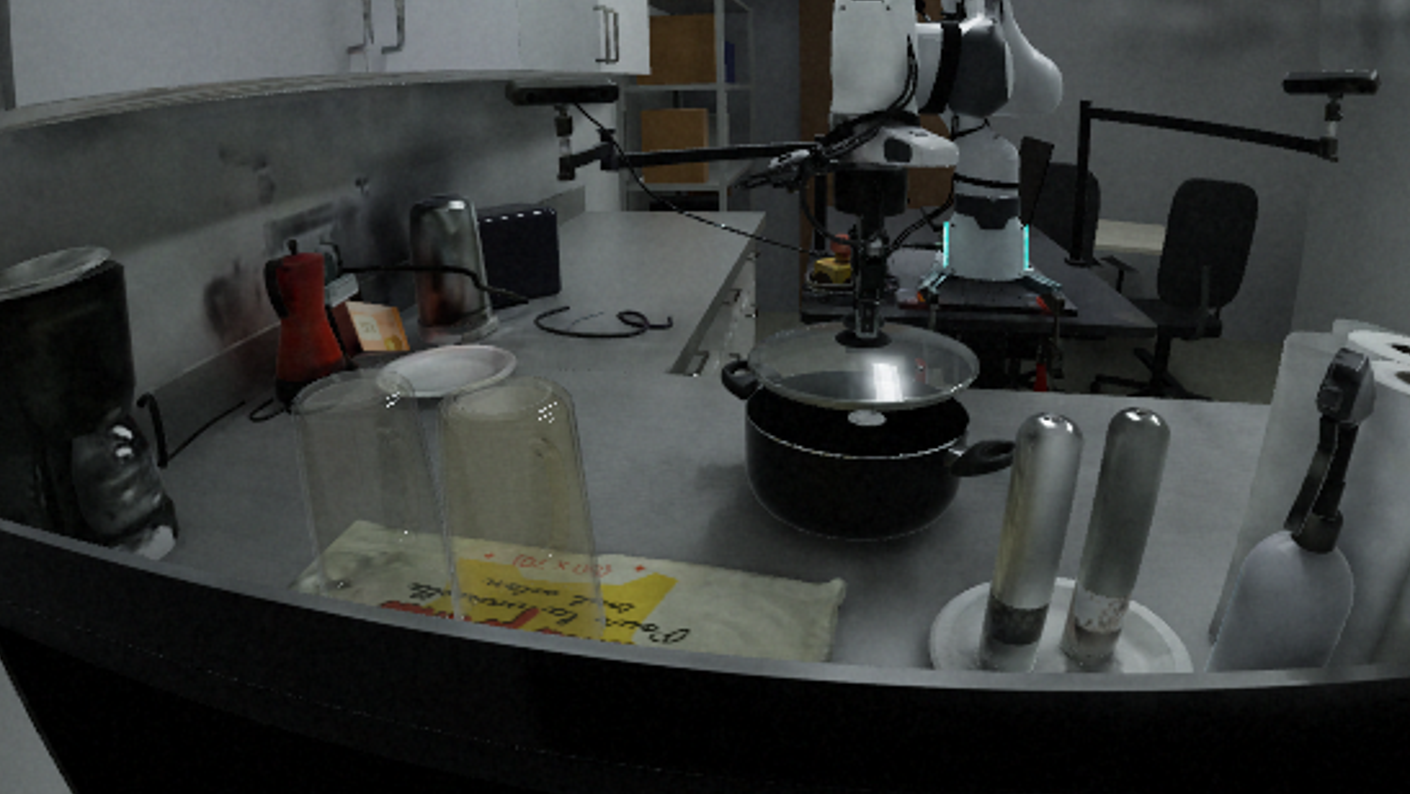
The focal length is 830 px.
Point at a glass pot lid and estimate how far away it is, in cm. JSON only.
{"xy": [913, 372], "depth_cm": 77.4}
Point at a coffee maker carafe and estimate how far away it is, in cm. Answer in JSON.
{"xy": [130, 488], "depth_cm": 76.7}
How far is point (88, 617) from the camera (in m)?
0.650
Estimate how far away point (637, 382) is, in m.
1.261
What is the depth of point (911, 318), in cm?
125.5
